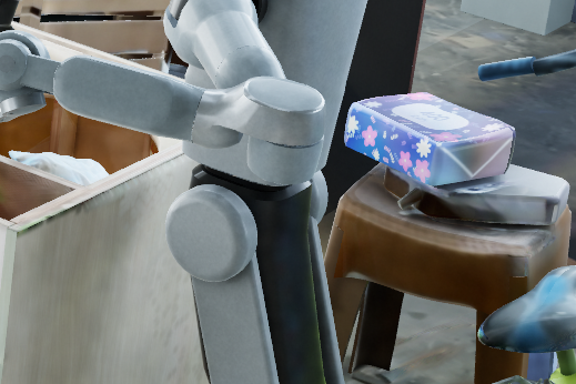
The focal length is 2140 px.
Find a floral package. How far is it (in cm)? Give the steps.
Position in the image: (435, 130)
Endpoints: (349, 108), (508, 169)
Span in the image = √((508 − 349)² + (169 − 108)²) = 170 px
True span ≈ 32.1 cm
Depth = focal length × true span / span in the image = 2140 × 32.1 / 170 = 404.1 cm
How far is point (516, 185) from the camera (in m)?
4.016
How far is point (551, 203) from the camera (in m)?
3.981
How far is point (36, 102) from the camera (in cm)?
269.6
